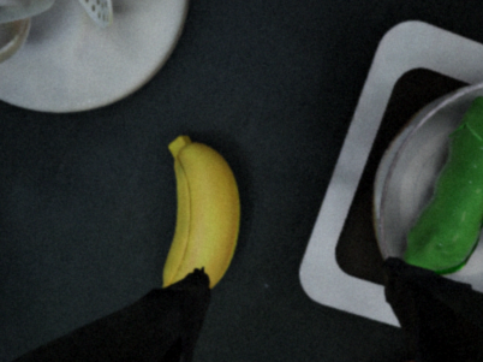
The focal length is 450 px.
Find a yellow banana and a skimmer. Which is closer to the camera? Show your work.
Yellow banana: pixel (198, 173), depth ~ 23.0 cm
Skimmer: pixel (103, 9), depth ~ 20.6 cm
Compare the depths: 20.6 < 23.0
Answer: skimmer
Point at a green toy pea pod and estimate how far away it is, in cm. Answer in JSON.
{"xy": [463, 182], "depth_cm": 20.0}
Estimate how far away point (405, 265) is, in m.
0.140
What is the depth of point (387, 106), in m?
0.225
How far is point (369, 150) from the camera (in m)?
0.229
